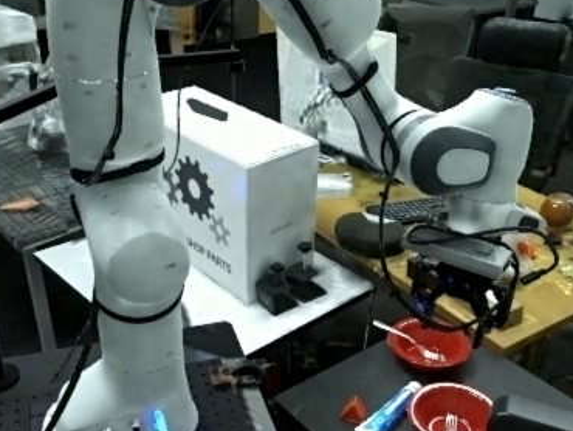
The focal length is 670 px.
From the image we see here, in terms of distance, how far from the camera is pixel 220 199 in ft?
5.751

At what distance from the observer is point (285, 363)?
257.4cm

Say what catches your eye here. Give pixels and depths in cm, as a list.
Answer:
- red bowl (460, 397): 132.2 cm

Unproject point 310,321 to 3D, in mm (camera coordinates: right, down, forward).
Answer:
(64, 284, 1760)

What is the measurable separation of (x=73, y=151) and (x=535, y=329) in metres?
1.204

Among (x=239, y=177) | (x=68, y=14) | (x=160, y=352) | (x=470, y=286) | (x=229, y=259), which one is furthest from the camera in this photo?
(x=229, y=259)

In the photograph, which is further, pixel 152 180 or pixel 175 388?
pixel 175 388

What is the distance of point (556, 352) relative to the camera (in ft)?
8.808

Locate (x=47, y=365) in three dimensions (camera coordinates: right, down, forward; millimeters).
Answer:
(-415, 259, 1131)

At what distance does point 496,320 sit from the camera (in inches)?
35.73

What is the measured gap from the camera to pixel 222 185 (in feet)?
5.665

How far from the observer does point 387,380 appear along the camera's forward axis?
141.6 cm

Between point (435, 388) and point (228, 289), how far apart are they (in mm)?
728

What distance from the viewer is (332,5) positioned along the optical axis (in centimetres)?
68.4

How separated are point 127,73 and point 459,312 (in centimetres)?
115.3

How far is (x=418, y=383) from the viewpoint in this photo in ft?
4.454

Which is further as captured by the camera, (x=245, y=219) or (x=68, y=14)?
(x=245, y=219)

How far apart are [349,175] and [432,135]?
144.9 cm
